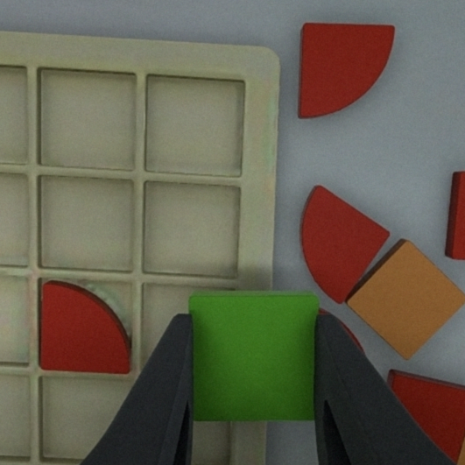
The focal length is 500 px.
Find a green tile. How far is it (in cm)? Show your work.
Pixel: (243, 349)
Edges: (253, 290), (253, 420)
Size in the image = 420 − 290 = 130 px
Physical size ≈ 2.5 cm
Distance = focal length × physical size ÷ size in the image = 500 × 2.5 ÷ 130 = 9.6 cm
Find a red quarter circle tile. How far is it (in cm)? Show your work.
Pixel: (354, 236)
Edges: (299, 223), (365, 269)
Size in the image = √((365 − 299)² + (269 − 223)²) = 80 px
Physical size ≈ 2.2 cm
Distance = focal length × physical size ÷ size in the image = 500 × 2.2 ÷ 80 = 13.8 cm
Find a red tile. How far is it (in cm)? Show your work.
Pixel: (333, 79)
Edges: (345, 107), (347, 23)
Size in the image = √((347 − 345)² + (107 − 23)²) = 84 px
Physical size ≈ 2.2 cm
Distance = focal length × physical size ÷ size in the image = 500 × 2.2 ÷ 84 = 13.1 cm
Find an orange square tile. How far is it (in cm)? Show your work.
Pixel: (391, 307)
Edges: (372, 267), (437, 330)
Size in the image = √((437 − 372)² + (330 − 267)²) = 91 px
Physical size ≈ 2.5 cm
Distance = focal length × physical size ÷ size in the image = 500 × 2.5 ÷ 91 = 13.7 cm
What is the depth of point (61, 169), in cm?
13.6
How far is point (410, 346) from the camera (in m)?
0.142
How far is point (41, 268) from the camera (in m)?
0.139
